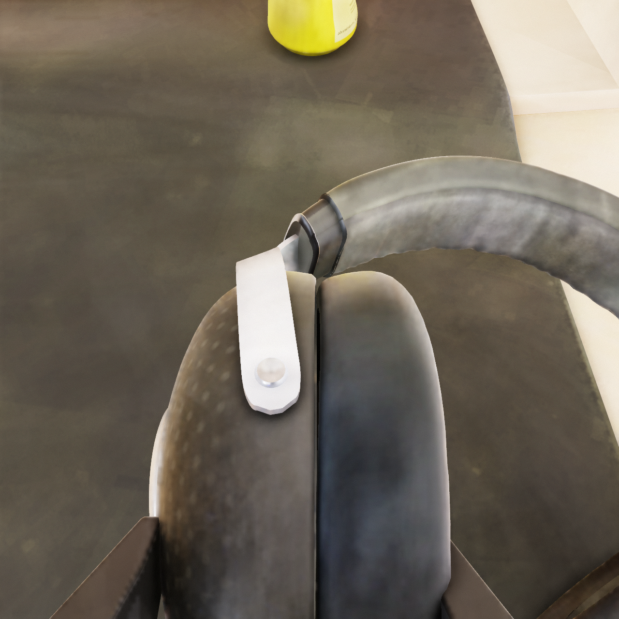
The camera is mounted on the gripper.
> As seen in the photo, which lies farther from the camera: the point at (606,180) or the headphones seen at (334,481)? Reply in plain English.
The more distant is the point at (606,180).
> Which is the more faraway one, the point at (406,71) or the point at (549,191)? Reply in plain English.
The point at (406,71) is further.
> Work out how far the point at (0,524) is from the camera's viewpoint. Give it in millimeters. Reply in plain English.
259 mm or so.
